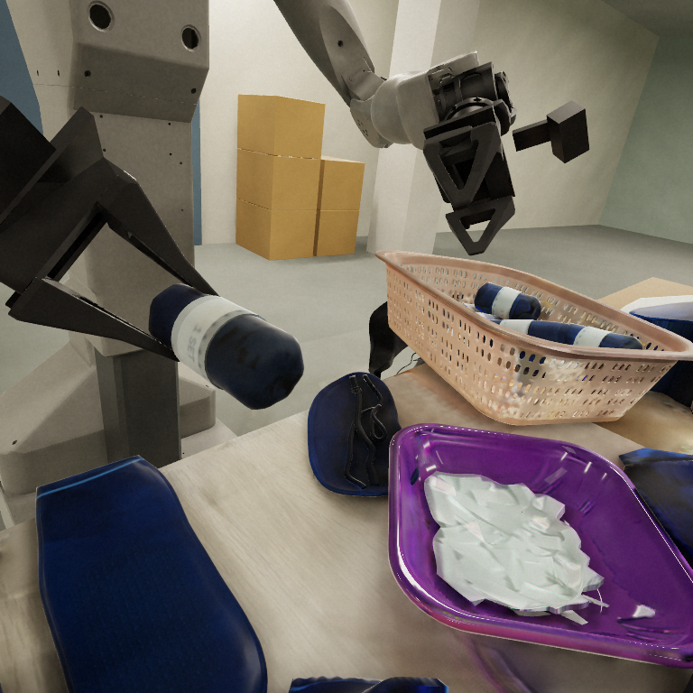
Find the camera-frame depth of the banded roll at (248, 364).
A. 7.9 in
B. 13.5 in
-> A.
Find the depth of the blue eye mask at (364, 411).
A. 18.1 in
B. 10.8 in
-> A.
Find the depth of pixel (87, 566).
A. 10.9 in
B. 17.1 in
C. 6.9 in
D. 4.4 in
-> A.
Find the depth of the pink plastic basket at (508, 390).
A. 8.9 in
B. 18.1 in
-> B.
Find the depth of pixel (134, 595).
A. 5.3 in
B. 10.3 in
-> B.
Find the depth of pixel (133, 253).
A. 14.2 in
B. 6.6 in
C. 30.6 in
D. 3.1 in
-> C.
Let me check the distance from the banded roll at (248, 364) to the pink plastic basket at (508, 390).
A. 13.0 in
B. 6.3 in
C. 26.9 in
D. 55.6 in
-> A.
